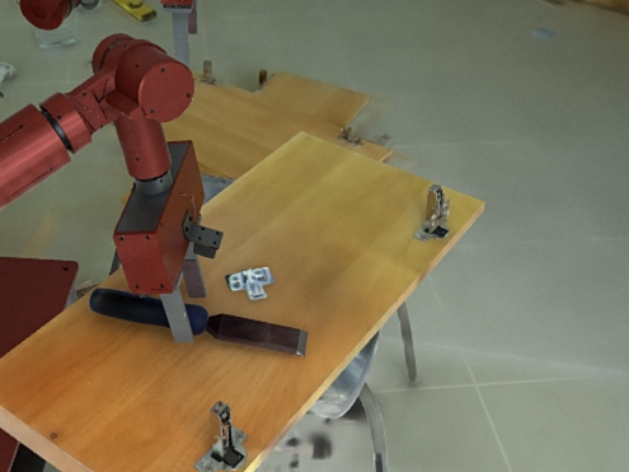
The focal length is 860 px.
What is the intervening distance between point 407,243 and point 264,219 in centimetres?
18.7

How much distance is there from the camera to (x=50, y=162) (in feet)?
2.278

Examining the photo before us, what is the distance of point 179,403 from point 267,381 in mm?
97

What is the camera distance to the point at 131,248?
0.795 m

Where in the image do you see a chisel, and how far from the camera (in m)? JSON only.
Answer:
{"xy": [290, 344], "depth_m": 0.953}

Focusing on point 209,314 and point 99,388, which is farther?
point 209,314

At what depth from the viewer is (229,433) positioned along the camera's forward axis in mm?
830

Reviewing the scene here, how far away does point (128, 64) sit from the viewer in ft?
2.334

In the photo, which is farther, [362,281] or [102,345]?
[362,281]

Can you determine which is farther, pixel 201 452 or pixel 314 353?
pixel 314 353

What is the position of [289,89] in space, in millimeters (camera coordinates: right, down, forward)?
(-67, -378, 2234)

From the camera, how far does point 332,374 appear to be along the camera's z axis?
0.934 meters

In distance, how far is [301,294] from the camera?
3.371 feet

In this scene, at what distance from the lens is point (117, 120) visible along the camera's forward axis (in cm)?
78.4

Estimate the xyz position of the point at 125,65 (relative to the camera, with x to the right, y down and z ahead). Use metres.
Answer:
(-0.159, -0.143, 0.714)

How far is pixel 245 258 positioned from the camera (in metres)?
1.072

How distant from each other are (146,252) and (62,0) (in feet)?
1.680

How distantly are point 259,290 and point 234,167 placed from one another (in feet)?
3.044
